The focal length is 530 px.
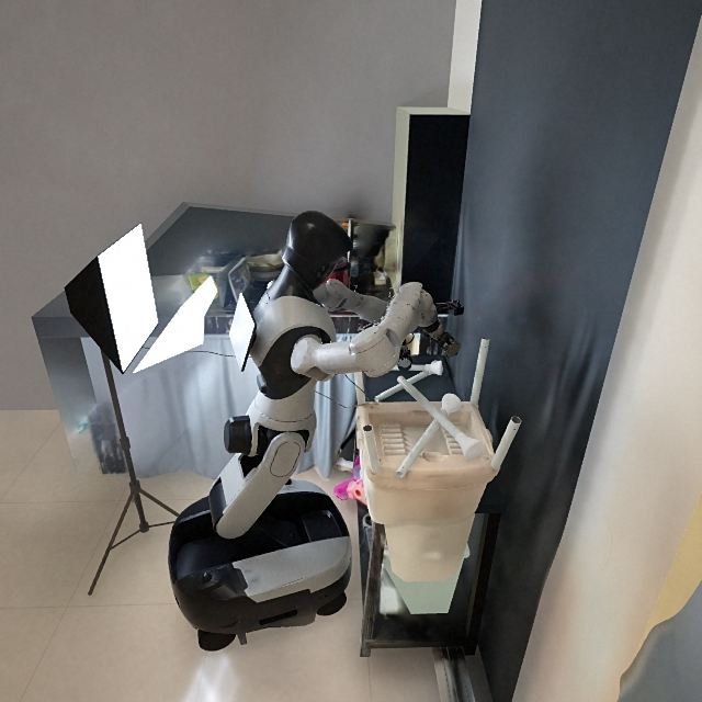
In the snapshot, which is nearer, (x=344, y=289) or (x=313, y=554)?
(x=313, y=554)

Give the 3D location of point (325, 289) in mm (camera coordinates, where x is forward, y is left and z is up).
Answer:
(2170, 106, 255)

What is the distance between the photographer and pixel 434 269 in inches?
98.03

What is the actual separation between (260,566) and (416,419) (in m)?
0.85

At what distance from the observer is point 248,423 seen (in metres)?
1.93

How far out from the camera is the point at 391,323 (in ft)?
4.71

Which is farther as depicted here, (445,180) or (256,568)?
(445,180)

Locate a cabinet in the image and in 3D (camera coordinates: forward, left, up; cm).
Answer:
(433,180), at (230.4, -36.2, 74.6)

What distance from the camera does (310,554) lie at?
206.4 cm

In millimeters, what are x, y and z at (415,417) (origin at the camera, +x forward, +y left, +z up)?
(1771, -216, -223)

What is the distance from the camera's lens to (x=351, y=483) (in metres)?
2.70

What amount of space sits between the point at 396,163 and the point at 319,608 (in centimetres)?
218.6

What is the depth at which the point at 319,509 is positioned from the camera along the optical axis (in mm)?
2429

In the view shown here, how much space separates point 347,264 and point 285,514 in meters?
1.21

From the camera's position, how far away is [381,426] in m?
1.75

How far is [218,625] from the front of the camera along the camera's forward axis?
193.6 centimetres

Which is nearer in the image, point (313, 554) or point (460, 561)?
point (460, 561)

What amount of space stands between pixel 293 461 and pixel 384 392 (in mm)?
527
